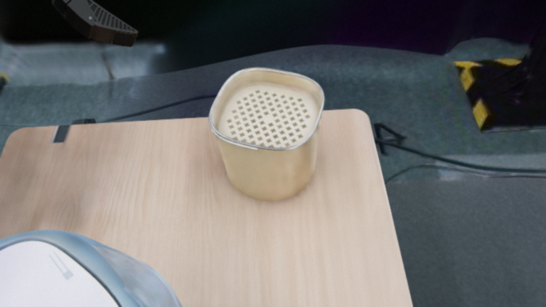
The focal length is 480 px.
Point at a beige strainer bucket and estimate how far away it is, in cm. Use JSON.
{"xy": [282, 178], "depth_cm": 65.1}
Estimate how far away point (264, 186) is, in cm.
66.8
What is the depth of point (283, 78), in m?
0.689
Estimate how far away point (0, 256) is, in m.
0.376
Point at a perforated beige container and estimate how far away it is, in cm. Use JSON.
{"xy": [226, 99], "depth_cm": 68.0}
